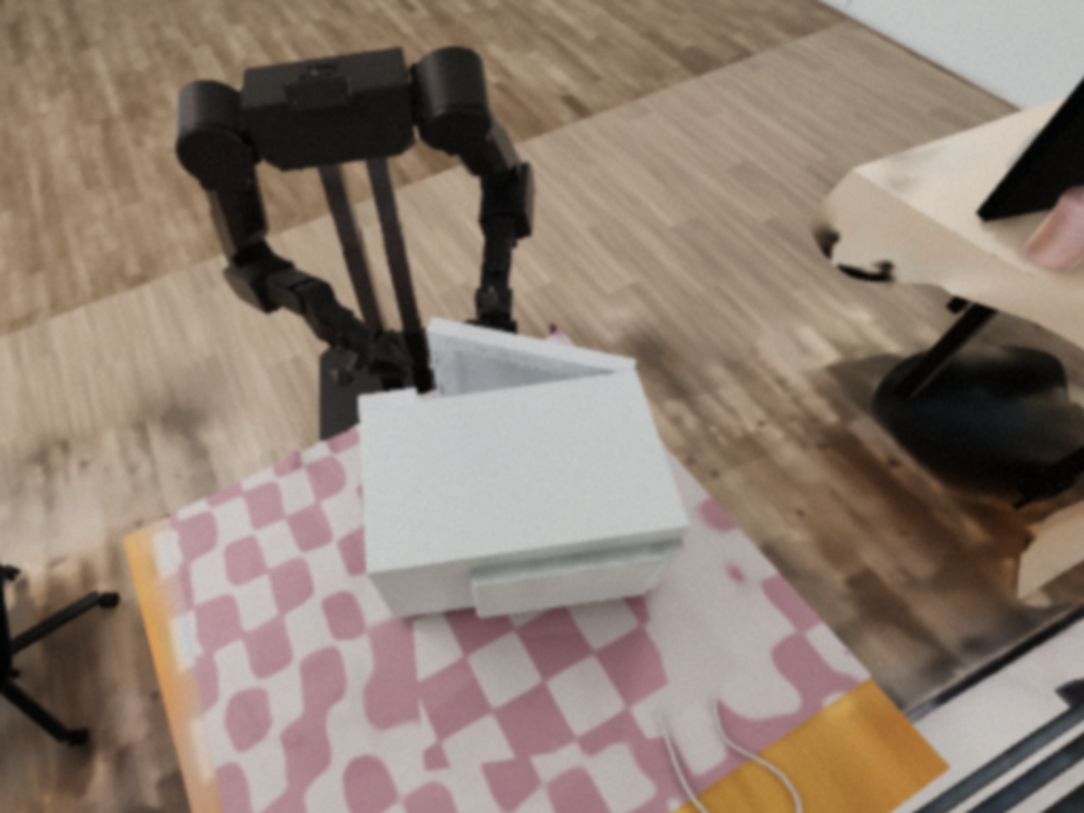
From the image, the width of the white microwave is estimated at 17.7 inches.
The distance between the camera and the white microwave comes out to 34.3 inches.
